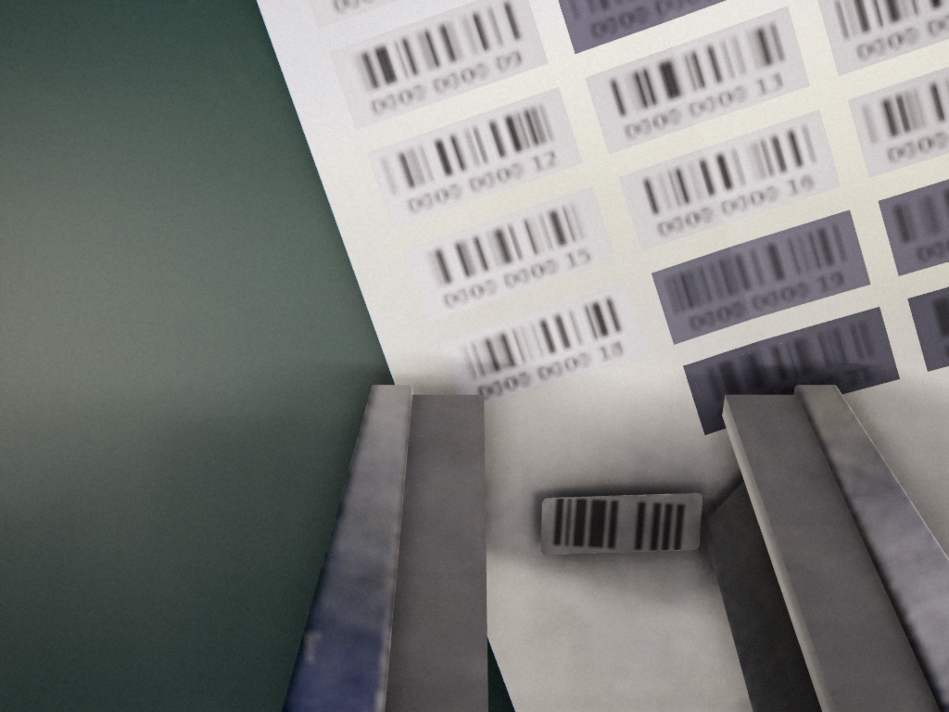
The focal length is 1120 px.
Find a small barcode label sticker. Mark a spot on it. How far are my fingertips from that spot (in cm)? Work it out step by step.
Where the fingertips would meet: pixel (599, 471), depth ≈ 12.2 cm
Small barcode label sticker: pixel (651, 523), depth ≈ 12.6 cm
Forward = object depth - fingertip depth = 12.6 - 12.2 = 0.4 cm
Right of the fingertips ≈ 0.6 cm
Down from the fingertips ≈ 0.6 cm
Straight-line distance = √(forward² + right² + down²) = √(0.4² + 0.6² + 0.6²) = 0.9 cm
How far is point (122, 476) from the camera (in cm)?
13.2
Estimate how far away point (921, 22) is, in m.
0.115
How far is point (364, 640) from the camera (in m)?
0.086
